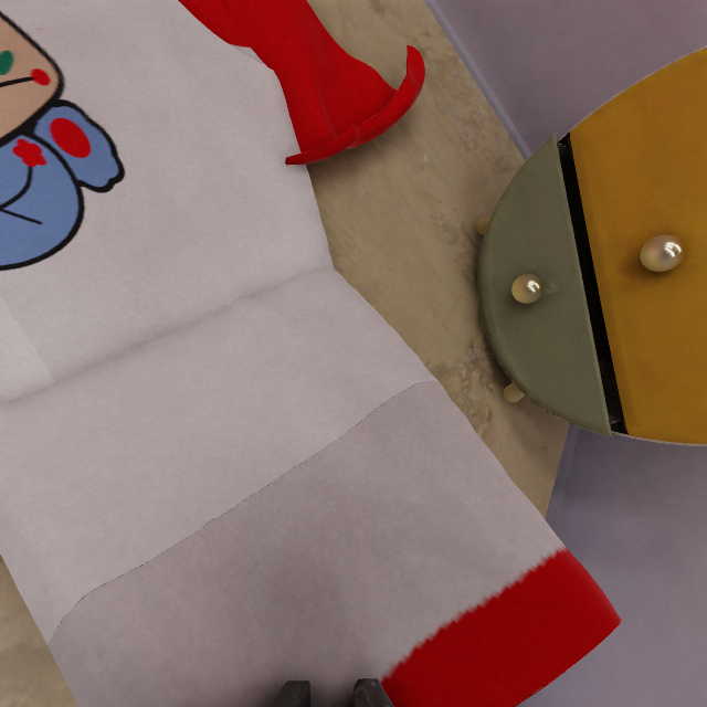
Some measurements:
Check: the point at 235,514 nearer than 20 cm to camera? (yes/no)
Yes.
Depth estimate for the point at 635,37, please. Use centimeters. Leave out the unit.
36.9
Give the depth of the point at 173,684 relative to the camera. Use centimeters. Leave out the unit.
8.4
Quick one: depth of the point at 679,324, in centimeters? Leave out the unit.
24.3
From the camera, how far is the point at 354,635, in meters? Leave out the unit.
0.091
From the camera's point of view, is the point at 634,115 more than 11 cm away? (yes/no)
Yes.
